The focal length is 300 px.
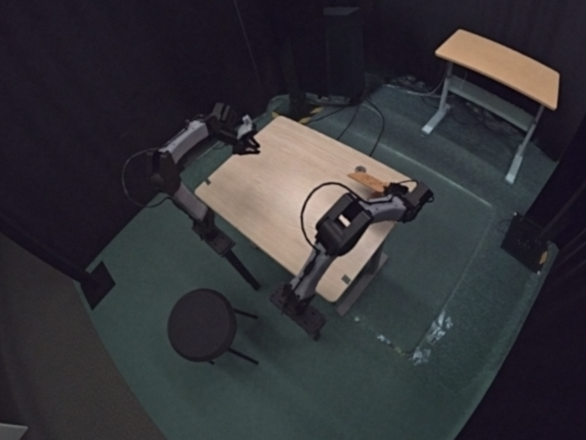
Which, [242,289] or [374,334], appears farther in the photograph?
[242,289]

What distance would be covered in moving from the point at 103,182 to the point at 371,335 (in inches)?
78.93

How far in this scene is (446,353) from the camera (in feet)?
4.38

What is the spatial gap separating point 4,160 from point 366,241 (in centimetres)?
200.5

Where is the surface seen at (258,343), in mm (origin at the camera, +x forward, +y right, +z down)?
(1546, -188, 689)

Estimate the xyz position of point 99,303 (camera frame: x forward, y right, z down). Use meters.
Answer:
(1.829, -1.439, 0.625)

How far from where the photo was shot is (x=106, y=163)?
5.733ft

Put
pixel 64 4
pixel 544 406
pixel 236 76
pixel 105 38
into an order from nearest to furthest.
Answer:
pixel 544 406, pixel 64 4, pixel 105 38, pixel 236 76

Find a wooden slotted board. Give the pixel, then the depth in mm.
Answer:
(367, 177), 1068 mm

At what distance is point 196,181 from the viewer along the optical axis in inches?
89.52

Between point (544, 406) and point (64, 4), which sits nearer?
point (544, 406)

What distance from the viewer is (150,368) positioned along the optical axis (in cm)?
153.8

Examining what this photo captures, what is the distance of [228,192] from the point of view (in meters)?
1.26

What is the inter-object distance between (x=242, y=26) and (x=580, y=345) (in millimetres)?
2632

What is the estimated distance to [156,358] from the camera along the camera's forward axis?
1.57 meters

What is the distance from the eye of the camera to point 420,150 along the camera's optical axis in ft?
6.80

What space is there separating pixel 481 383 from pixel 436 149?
5.436ft

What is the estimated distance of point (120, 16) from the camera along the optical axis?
1264 millimetres
